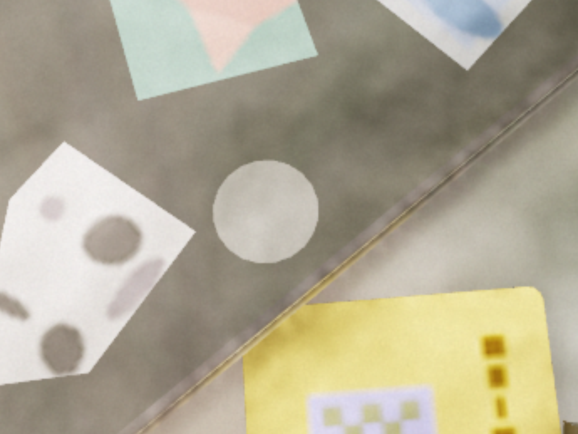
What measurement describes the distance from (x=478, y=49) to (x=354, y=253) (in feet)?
0.20

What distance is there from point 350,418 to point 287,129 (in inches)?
3.03

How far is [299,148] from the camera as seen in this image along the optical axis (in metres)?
0.21

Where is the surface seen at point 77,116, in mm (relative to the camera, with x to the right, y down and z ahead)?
(-53, -25, 220)

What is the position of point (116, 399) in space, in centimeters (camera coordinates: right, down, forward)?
(-4.1, 4.3, 20.4)

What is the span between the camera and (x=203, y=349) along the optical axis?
20.5cm

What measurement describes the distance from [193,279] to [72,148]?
0.150 ft

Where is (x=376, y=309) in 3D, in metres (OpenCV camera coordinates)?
(0.024, 0.025, 0.230)

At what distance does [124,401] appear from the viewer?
0.670 ft

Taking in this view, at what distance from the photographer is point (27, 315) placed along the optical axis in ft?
0.69

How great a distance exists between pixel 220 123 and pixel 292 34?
30 mm

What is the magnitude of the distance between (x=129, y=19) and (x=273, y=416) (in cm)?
11.0

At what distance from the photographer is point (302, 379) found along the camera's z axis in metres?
0.23

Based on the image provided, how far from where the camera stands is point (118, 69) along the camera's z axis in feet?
0.73

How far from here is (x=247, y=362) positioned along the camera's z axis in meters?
0.23

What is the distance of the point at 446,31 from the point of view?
0.22 meters

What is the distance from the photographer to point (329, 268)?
0.21 metres

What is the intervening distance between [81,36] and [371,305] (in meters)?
0.10
